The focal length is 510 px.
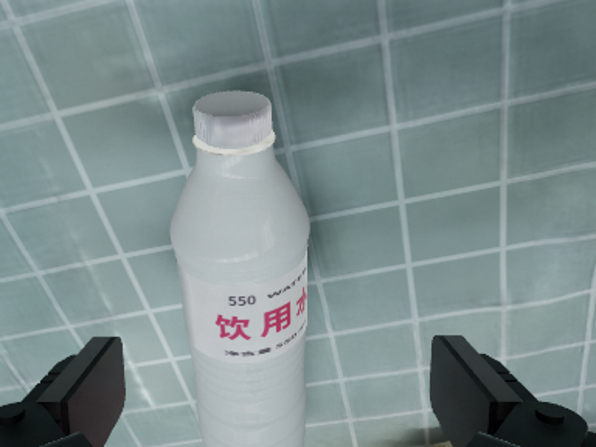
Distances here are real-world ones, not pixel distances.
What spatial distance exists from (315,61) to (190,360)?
190 mm

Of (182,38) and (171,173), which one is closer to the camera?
(182,38)

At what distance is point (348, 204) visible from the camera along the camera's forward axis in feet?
0.826

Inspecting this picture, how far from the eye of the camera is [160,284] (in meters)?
0.272

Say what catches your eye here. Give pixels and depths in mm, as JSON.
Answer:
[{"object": "plastic water bottle", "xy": [246, 197], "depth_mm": 190}]

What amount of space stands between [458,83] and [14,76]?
19.0 centimetres

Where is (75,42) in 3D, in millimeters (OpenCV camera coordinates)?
(-92, -75, 204)

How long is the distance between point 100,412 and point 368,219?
0.167 metres

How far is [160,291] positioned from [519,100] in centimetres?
20.0

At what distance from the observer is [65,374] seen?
0.366ft

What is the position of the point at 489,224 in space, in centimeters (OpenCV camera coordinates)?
(9.6, 0.0, 26.3)

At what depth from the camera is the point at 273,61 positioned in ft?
0.700

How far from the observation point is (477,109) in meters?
0.230

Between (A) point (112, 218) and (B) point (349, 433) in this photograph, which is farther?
(B) point (349, 433)

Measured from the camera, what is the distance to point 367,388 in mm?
322

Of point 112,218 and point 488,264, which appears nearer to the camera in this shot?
point 112,218

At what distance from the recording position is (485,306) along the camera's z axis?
0.954 feet

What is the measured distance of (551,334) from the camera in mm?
302
